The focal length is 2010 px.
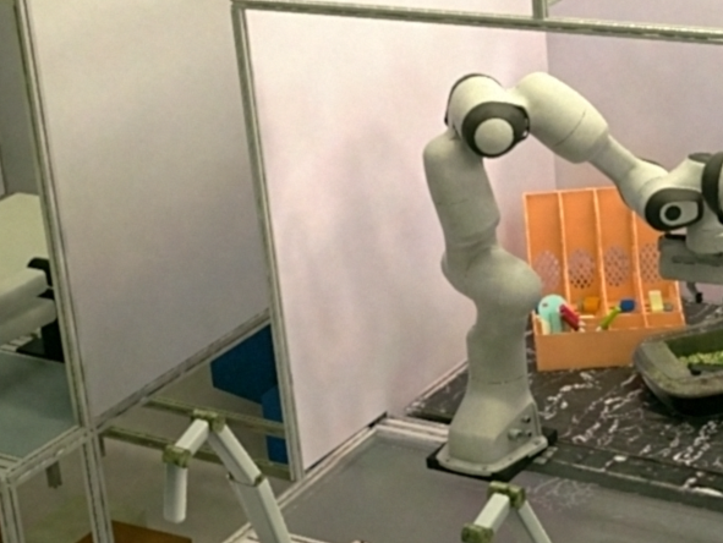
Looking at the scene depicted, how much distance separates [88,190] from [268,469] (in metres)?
1.53

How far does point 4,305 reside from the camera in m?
4.29

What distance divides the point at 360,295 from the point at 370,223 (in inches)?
5.61

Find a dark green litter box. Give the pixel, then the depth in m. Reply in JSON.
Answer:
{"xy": [686, 405], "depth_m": 3.890}

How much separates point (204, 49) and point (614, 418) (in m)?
1.19

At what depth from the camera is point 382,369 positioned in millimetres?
4043

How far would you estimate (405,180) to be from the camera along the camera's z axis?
13.205ft

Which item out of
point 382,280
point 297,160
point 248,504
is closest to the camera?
point 248,504

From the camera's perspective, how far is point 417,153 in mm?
4052

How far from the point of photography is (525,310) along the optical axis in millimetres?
3660

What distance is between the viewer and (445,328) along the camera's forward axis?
4238 millimetres

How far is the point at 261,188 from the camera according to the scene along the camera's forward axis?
3614 mm

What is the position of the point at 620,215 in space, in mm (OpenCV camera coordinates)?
(563, -121, 4386)

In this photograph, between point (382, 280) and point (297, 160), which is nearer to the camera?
point (297, 160)

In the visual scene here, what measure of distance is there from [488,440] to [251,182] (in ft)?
3.44

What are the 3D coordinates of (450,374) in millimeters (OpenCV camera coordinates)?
(187, 217, 4238)

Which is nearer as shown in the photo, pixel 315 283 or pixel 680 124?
pixel 315 283

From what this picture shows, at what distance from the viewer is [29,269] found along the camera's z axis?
439.5 centimetres
